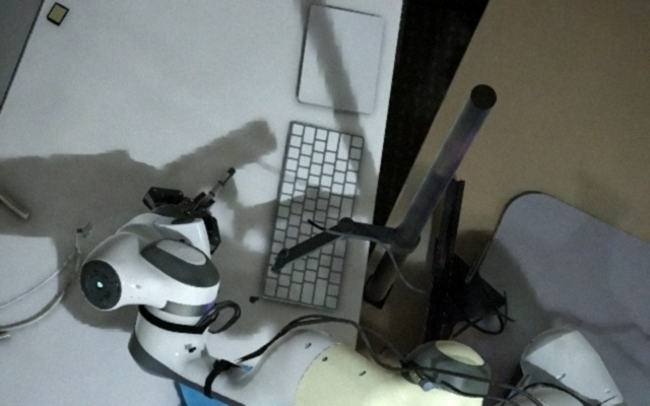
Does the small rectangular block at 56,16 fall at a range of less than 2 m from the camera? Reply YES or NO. NO
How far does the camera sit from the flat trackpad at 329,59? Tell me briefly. 3.57 m from the camera.
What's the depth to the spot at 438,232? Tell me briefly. Estimated at 3.72 m.
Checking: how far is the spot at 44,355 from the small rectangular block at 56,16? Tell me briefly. Roughly 0.53 m.
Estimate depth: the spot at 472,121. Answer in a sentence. It's 2.87 m away.
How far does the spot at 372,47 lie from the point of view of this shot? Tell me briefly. Looks like 3.59 m.
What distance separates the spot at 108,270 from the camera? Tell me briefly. Roughly 3.11 m.
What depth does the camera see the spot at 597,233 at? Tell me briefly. Somewhere near 3.74 m.
